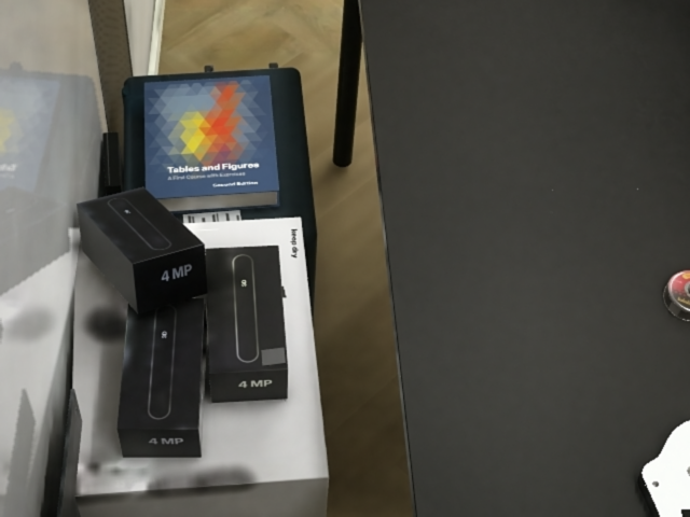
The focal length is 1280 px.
Input: Which is the more distant of the blue book at pixel (208,167) and pixel (23,490)?
A: pixel (23,490)
B: the blue book at pixel (208,167)
Output: B: the blue book at pixel (208,167)
Input: I want to know how far the black box at pixel (157,431) is from the camera.
A: 1.58 m
B: 3.02 m
Output: A: 1.58 m
Input: Let me know whether pixel (214,92) is farther from the camera than 1 m.
A: No
B: Yes
Output: B: Yes
Input: Which has the larger distance to the camera, pixel (133,455) or pixel (167,152)?
A: pixel (167,152)
B: pixel (133,455)
Output: A: pixel (167,152)
Input: What's the z-distance of pixel (375,420) from the camera?
A: 23.12 m
B: 4.97 m
C: 10.72 m
D: 2.31 m
Output: D: 2.31 m
